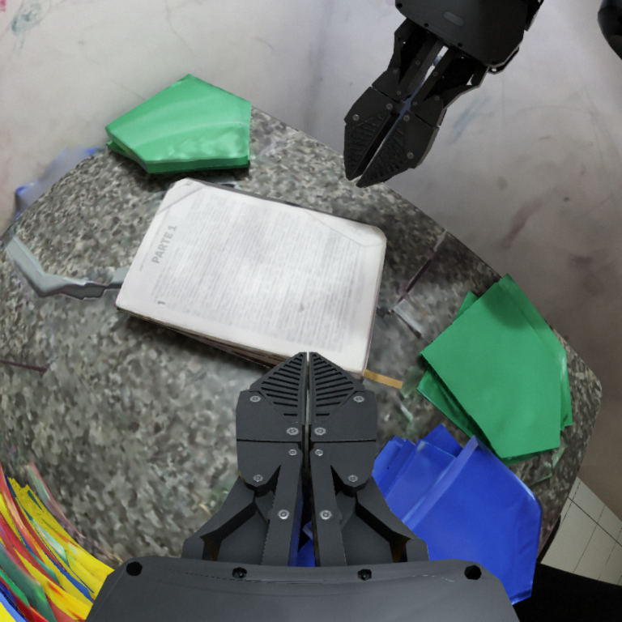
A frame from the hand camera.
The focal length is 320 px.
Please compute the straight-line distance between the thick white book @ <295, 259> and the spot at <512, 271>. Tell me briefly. 61.1 centimetres
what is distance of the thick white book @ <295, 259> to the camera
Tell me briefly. 26.0 centimetres from the camera.
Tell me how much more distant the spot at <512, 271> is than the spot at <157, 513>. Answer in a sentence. The spot at <512, 271> sits 43.6 centimetres further back.
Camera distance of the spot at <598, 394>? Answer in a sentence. I'd say 29.2 centimetres.
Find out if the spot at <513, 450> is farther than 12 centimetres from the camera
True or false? True.
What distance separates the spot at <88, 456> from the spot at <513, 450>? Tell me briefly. Around 38.0 centimetres.
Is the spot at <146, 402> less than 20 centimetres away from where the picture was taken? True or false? False.
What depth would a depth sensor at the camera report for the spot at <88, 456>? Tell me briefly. Somewhere near 21.0 centimetres.
